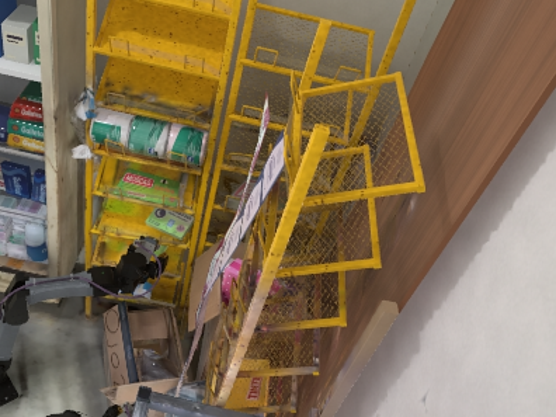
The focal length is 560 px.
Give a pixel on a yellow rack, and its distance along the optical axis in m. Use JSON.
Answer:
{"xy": [167, 35], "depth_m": 1.365}

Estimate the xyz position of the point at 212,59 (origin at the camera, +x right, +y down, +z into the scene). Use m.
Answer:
(-0.160, -0.365, 1.363)

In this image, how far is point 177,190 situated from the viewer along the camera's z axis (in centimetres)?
162.8

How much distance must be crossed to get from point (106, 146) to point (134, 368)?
65.1cm

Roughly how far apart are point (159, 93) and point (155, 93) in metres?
0.011

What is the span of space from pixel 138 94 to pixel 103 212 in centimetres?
46.0

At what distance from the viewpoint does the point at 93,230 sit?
1693 millimetres

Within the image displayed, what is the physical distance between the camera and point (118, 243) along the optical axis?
6.102 feet

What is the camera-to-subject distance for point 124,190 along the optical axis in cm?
160.4

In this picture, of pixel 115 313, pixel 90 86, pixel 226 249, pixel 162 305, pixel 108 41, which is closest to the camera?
pixel 226 249

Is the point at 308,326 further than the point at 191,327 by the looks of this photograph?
No

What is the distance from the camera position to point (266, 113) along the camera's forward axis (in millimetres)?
903

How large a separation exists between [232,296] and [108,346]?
73.7 cm

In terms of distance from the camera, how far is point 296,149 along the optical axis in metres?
0.874

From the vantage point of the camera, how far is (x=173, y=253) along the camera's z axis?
187.6 centimetres

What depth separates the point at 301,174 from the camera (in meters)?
0.736

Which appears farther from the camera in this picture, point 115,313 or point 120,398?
point 115,313

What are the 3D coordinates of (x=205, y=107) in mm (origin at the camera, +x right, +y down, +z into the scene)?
(-192, -269, 1475)
